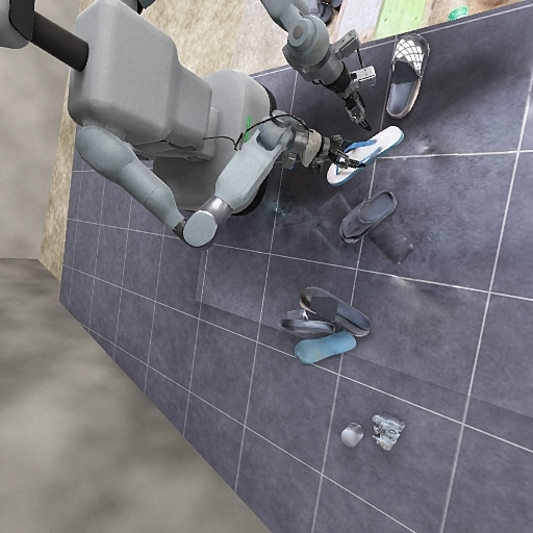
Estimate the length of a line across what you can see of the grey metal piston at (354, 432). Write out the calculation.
Actual span ≈ 8.4 cm
Endpoints: (344, 443), (360, 426)
Span in pixels = √((360 − 344)² + (443 − 426)²) = 23 px
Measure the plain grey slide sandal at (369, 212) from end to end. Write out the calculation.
Actual span ≈ 23.3 cm
Endpoints: (340, 237), (392, 194)
Span in pixels = √((392 − 340)² + (237 − 194)²) = 67 px
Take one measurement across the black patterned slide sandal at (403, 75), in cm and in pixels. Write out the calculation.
Actual span ≈ 10.9 cm
Endpoints: (391, 72), (421, 80)
Span in pixels = √((421 − 391)² + (80 − 72)²) = 31 px
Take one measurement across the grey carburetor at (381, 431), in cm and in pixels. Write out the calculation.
Actual span ≈ 9.7 cm
Endpoints: (376, 441), (391, 415)
Span in pixels = √((391 − 376)² + (441 − 415)²) = 30 px
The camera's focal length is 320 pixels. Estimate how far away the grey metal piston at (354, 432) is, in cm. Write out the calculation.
Distance from the camera = focal length × actual span ÷ span in pixels = 320 × 8.4 ÷ 23 = 116.9 cm
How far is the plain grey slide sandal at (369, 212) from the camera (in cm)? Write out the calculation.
Distance from the camera = focal length × actual span ÷ span in pixels = 320 × 23.3 ÷ 67 = 111.3 cm
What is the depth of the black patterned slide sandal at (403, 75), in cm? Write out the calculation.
Distance from the camera = focal length × actual span ÷ span in pixels = 320 × 10.9 ÷ 31 = 112.5 cm
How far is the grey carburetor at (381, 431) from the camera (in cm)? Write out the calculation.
Distance from the camera = focal length × actual span ÷ span in pixels = 320 × 9.7 ÷ 30 = 103.5 cm
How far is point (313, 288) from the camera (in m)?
1.180
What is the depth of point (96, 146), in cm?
80.3
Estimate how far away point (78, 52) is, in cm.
76.0
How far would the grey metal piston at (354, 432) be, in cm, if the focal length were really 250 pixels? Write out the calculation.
Distance from the camera = focal length × actual span ÷ span in pixels = 250 × 8.4 ÷ 23 = 91.3 cm
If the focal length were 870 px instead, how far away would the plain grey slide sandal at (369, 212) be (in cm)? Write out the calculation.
Distance from the camera = focal length × actual span ÷ span in pixels = 870 × 23.3 ÷ 67 = 302.6 cm
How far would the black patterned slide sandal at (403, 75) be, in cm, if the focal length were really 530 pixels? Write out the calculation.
Distance from the camera = focal length × actual span ÷ span in pixels = 530 × 10.9 ÷ 31 = 186.4 cm
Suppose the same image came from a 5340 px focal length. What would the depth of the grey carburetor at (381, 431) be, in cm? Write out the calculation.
Distance from the camera = focal length × actual span ÷ span in pixels = 5340 × 9.7 ÷ 30 = 1726.6 cm
